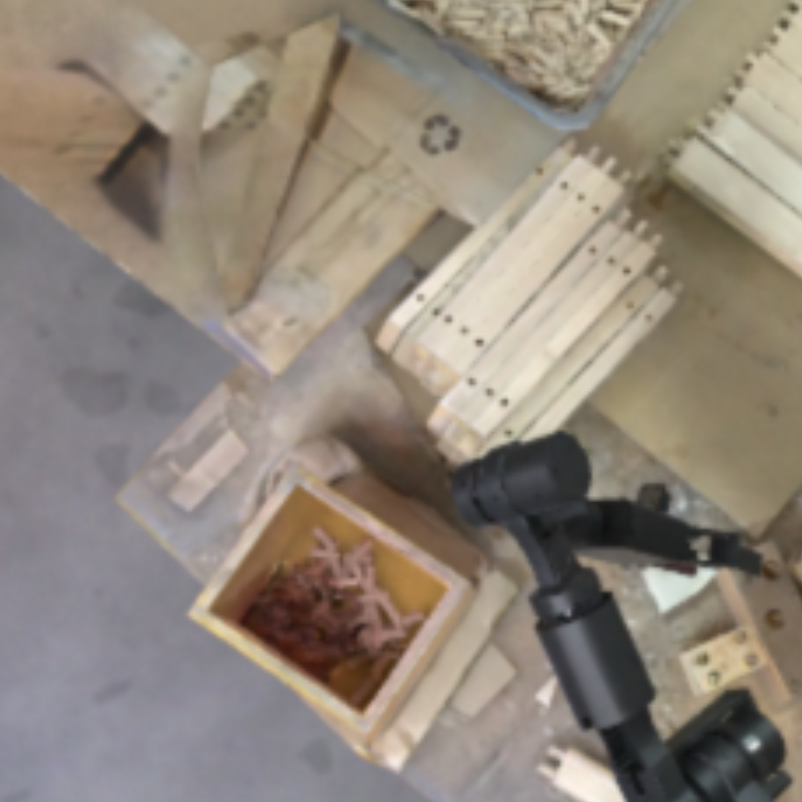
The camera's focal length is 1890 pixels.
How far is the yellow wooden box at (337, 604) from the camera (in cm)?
183.9
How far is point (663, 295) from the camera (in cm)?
203.8
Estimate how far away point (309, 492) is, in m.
1.894
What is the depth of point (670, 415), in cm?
205.5
